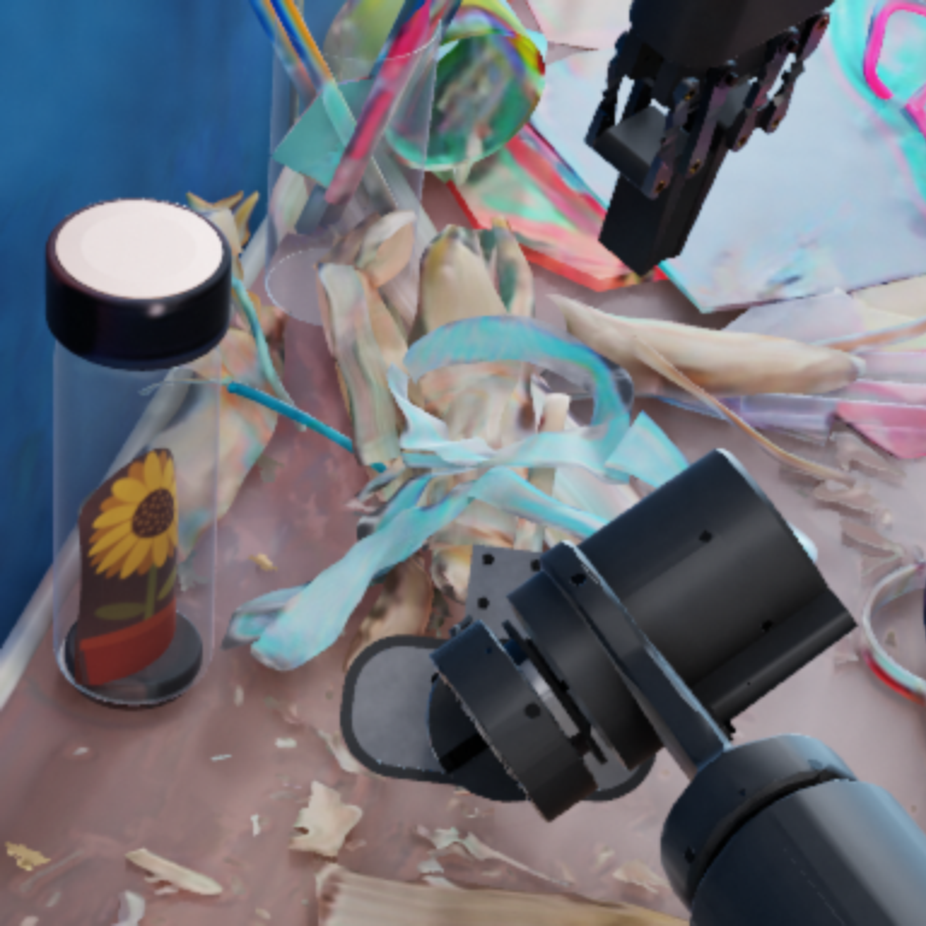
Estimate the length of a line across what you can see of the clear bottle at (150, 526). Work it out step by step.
True size ≈ 6.0 cm
Endpoints: (53, 524), (216, 529)
Apparent size = √((216 - 53)² + (529 - 524)²) = 163 px
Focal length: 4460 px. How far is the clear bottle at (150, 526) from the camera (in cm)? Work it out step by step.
Depth = focal length × true size / apparent size = 4460 × 6.0 / 163 = 164.2 cm
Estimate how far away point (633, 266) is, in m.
1.65
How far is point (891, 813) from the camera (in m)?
1.15
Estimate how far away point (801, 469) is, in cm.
179.9
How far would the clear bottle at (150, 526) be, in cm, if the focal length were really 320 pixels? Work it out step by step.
Depth = focal length × true size / apparent size = 320 × 6.0 / 163 = 11.8 cm
